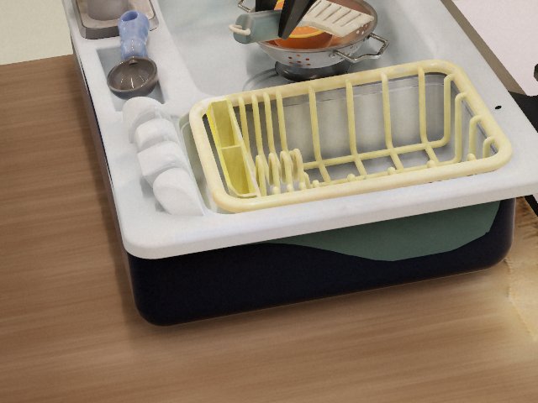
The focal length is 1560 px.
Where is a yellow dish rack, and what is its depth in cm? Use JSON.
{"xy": [229, 144], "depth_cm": 104.2}
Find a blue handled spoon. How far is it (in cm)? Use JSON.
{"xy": [127, 79], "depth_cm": 108.4}
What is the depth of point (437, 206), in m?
0.933
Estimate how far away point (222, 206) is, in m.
0.937
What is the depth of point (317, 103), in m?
1.046
